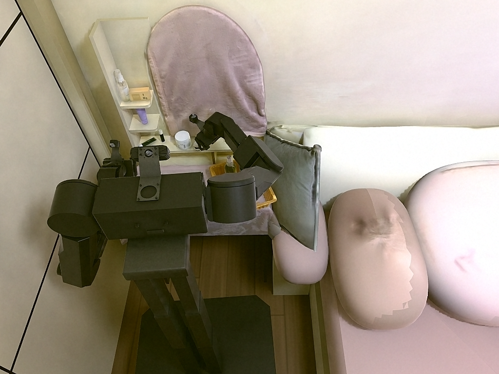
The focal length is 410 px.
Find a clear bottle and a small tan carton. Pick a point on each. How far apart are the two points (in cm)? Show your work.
Clear bottle: pixel (122, 89), depth ≈ 151.9 cm
Small tan carton: pixel (141, 96), depth ≈ 155.4 cm
Gap in the image plane ≈ 6.4 cm
Depth gap = 155.4 - 151.9 = 3.5 cm
Straight-line distance = √(gap in the image plane² + depth gap²) = √(6.4² + 3.5²) = 7.3 cm
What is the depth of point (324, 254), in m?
1.622
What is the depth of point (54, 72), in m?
1.491
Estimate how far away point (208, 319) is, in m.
1.416
